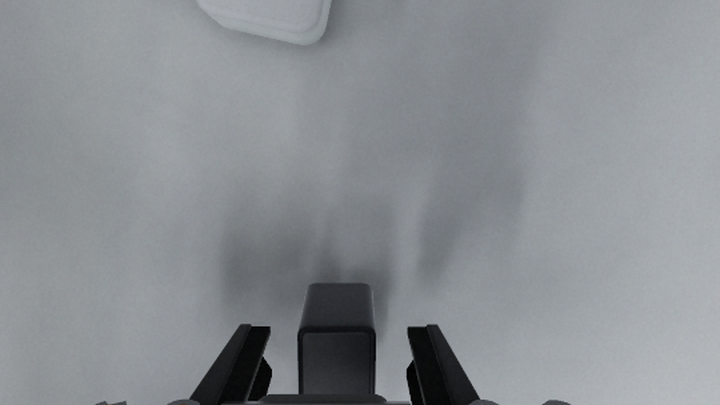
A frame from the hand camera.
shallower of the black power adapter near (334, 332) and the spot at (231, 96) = The black power adapter near (334, 332)
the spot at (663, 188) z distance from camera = 9.2 inches
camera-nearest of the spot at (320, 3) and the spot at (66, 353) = The spot at (320, 3)
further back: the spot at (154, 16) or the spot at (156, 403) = The spot at (156, 403)
